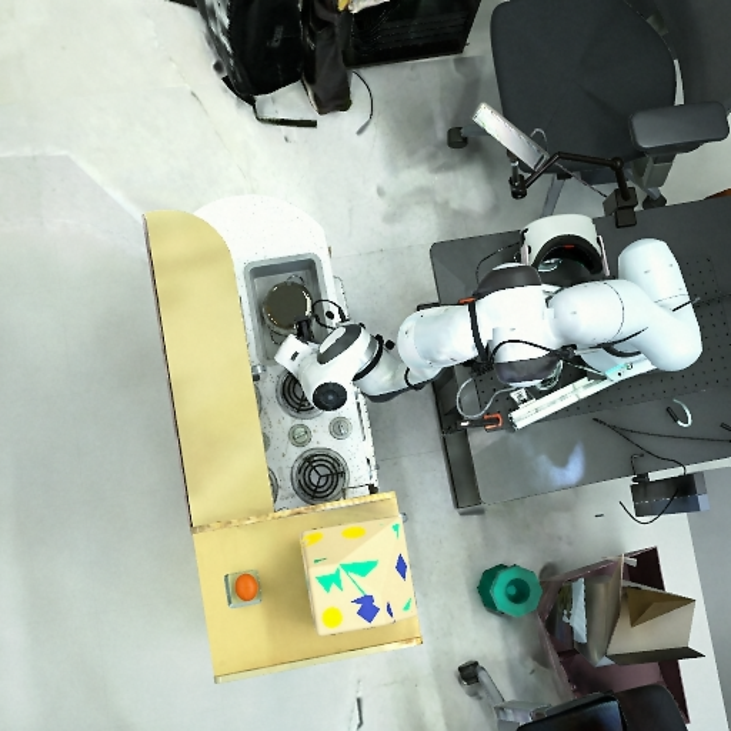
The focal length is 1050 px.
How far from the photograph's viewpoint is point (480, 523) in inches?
117.76

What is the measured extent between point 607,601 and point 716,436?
1.482 feet

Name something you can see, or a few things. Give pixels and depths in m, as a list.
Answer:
- green stand (521, 598): 2.801 m
- packing carton (651, 634): 2.424 m
- dark bag (323, 39): 2.887 m
- backpack (273, 36): 2.938 m
- small square container (229, 588): 1.907 m

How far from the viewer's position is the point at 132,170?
121.61 inches

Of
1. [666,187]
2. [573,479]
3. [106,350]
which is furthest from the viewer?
[666,187]

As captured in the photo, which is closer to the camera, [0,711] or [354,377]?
[354,377]

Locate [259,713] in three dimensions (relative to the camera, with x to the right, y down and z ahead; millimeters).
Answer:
(-289, 943, 2855)

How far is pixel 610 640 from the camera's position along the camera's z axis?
2.37 metres

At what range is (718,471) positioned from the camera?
3.07 m

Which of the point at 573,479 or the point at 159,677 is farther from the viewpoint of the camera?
the point at 159,677

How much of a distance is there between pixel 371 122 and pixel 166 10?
708 mm

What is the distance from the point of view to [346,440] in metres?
2.43

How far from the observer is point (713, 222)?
244.7cm

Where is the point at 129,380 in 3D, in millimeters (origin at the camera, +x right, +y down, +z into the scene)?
(-670, 42, 2982)

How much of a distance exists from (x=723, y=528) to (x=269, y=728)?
1406mm

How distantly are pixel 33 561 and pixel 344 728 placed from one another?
96.4cm

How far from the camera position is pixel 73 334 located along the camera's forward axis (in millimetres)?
2992

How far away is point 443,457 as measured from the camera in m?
3.02
